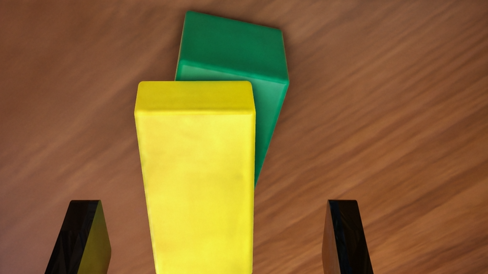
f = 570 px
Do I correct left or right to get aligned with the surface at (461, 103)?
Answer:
The answer is right.
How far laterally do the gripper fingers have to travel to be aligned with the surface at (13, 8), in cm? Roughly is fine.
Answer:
From here, 6 cm to the left.
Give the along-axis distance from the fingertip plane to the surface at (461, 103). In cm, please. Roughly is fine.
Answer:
5 cm or so.
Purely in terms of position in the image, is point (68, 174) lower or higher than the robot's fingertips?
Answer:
In the image, point (68, 174) appears higher than the robot's fingertips.
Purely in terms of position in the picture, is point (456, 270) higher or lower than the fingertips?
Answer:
Point (456, 270) is lower in the picture.
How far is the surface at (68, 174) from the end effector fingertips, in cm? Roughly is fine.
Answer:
roughly 8 cm
